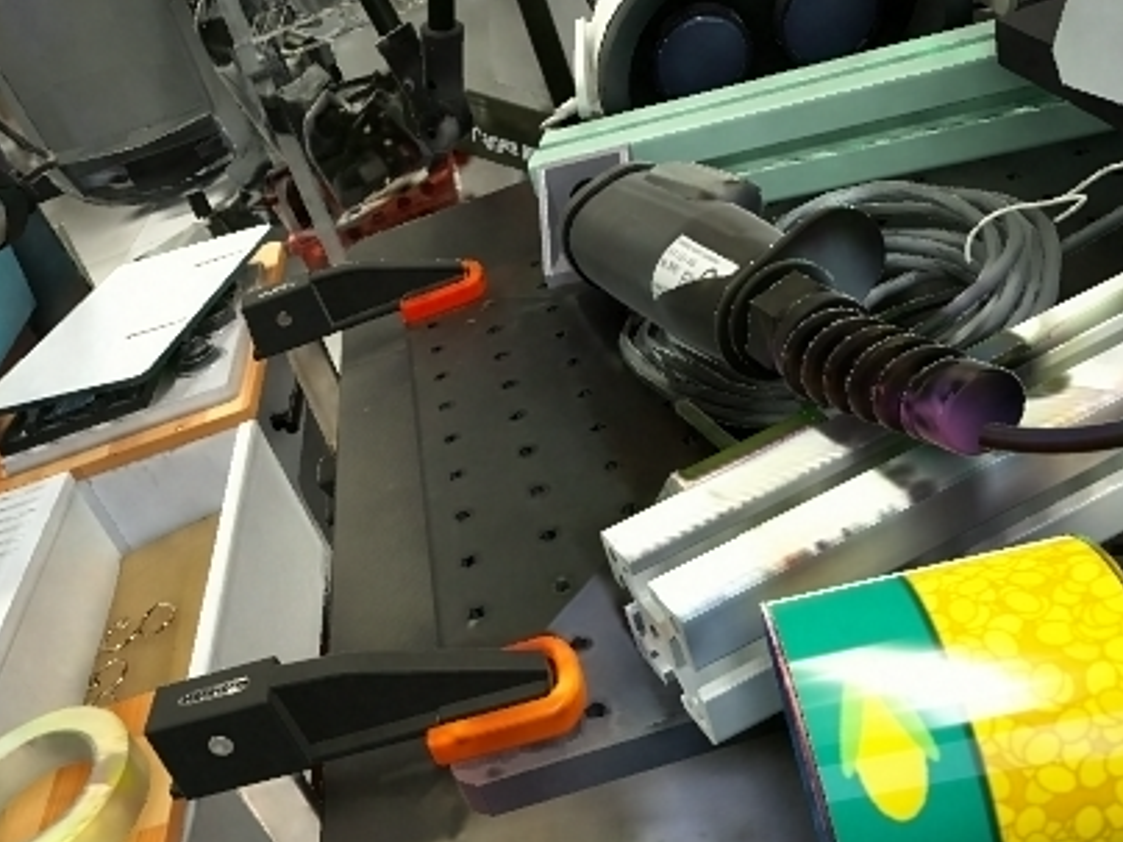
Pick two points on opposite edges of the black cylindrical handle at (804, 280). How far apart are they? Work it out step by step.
Actual span: about 4.7 cm
Opposite edges: (766, 380), (833, 205)
Span in pixels = sqrt((833 - 766)^2 + (380 - 205)^2) = 187 px
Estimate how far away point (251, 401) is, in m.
0.90
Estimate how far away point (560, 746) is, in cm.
26.3
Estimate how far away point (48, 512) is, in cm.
85.6
